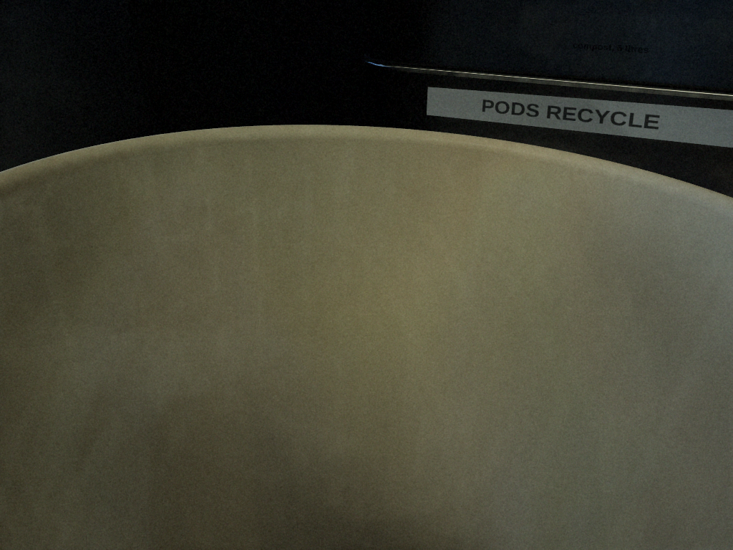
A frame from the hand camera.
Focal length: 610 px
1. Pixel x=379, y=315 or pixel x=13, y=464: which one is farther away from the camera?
pixel x=379, y=315
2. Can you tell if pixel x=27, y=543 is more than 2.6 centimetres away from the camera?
yes
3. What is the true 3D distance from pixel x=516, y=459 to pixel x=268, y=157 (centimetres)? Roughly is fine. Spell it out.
six centimetres
